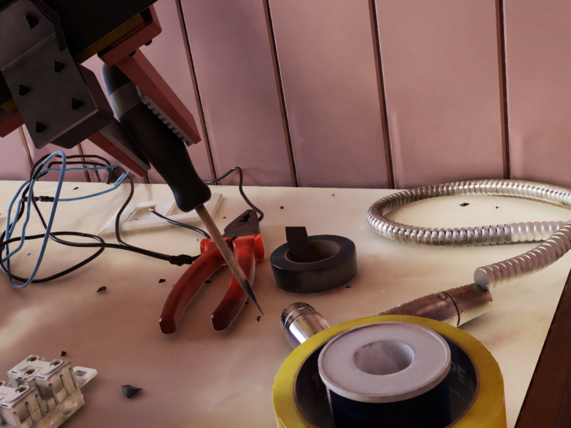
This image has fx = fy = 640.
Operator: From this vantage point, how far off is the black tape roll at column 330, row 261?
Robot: about 0.460 m
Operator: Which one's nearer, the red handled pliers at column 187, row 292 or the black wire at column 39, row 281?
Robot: the red handled pliers
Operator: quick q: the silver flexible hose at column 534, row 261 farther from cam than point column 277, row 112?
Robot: no
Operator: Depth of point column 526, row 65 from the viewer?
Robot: about 0.537 m
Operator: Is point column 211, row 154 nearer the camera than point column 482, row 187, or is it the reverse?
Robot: point column 482, row 187
